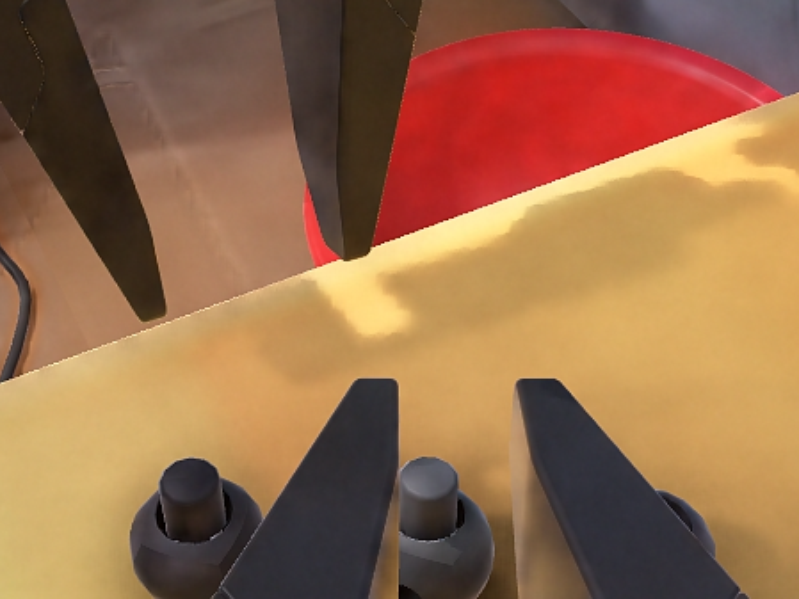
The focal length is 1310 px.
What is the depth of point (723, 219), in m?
0.230
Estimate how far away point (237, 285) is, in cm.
90.1
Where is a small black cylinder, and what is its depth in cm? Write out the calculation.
Location: (203, 509)
Edge pixels: (184, 458), (200, 541)
Apparent size = √((200 - 184)² + (541 - 458)²) = 85 px
Physical size ≈ 1.1 cm
Distance from the camera = focal length · physical size / apparent size = 1310 · 1.1 / 85 = 17.0 cm
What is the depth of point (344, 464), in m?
0.108
